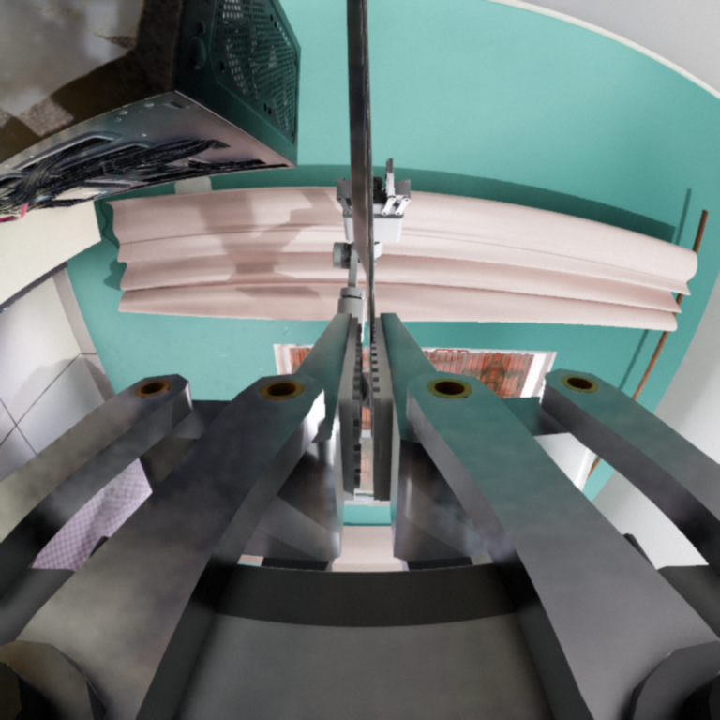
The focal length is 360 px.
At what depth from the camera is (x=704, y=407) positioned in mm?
989

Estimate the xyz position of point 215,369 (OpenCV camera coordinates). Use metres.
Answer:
(-0.544, 0.037, 1.260)

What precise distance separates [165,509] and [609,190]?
1220 mm

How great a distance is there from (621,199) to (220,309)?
4.102 ft

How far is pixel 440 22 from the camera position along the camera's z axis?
58.9cm

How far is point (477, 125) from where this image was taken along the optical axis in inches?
29.67

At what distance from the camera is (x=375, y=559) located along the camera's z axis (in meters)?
1.685

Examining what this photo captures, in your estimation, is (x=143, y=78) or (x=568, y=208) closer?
(x=143, y=78)

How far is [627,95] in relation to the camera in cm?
61.7

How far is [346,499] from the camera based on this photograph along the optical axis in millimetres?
62

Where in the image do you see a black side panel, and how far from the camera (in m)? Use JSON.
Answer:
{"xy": [358, 18], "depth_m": 0.075}

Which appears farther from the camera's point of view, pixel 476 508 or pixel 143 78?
pixel 143 78

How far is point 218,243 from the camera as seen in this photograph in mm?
876

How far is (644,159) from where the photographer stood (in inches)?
28.52

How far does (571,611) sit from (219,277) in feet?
3.441

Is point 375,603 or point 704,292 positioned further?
point 704,292

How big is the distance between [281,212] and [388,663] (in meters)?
0.881

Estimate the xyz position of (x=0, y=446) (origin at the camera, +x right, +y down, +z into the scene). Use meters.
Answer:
(-1.247, 0.301, 0.751)
